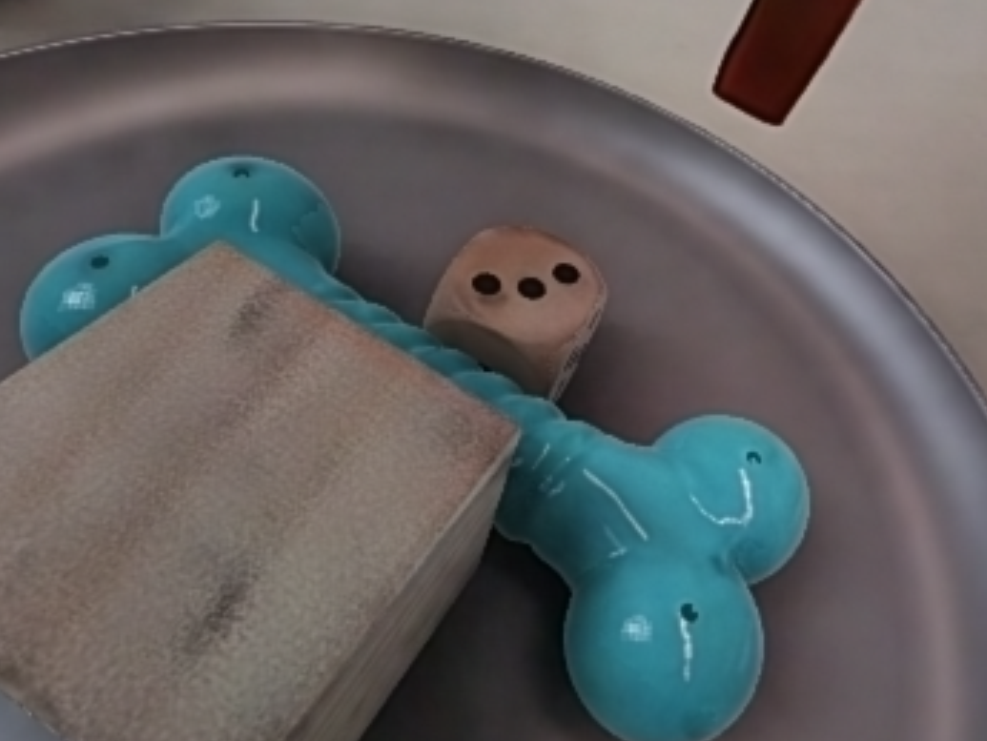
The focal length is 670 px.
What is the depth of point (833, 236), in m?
0.180
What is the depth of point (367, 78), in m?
0.186
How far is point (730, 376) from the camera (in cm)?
16.2
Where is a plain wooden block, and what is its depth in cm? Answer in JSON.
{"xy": [204, 576], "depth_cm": 6.4}
